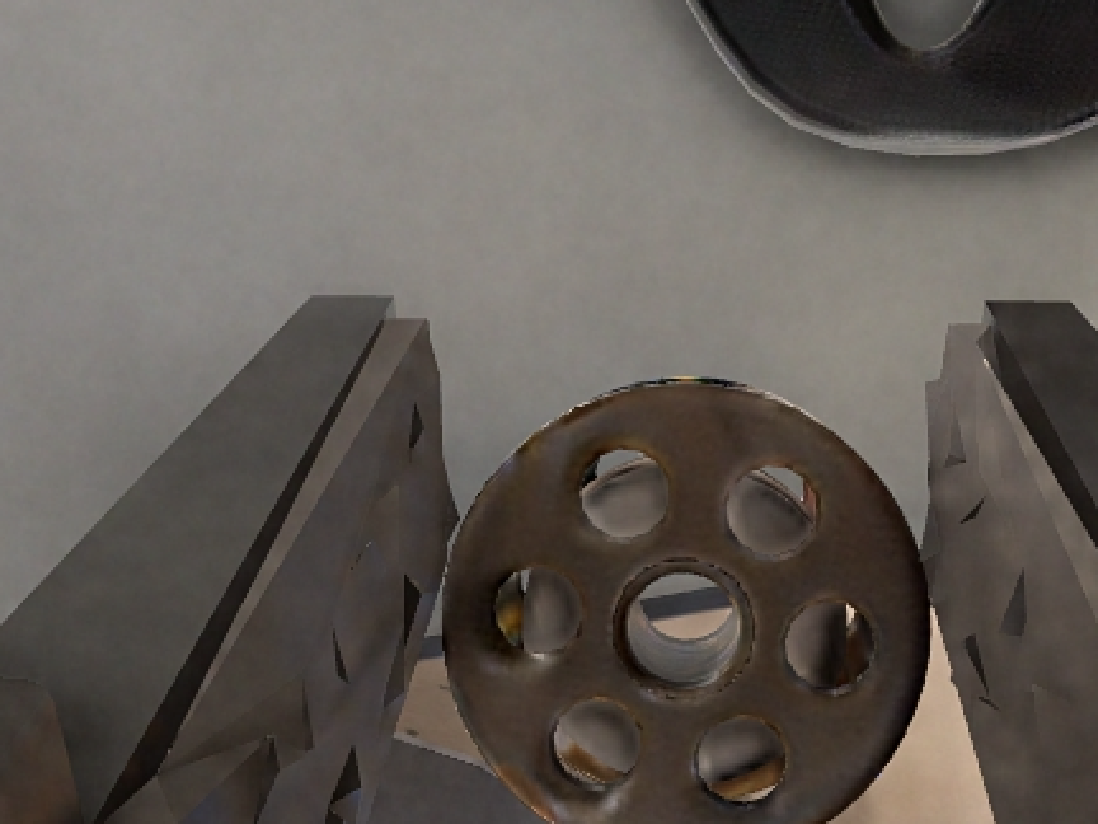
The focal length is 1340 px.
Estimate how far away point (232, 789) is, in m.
0.040
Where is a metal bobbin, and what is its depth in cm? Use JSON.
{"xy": [748, 690], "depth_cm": 7.1}
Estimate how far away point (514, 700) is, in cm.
7.2
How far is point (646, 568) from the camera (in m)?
0.071
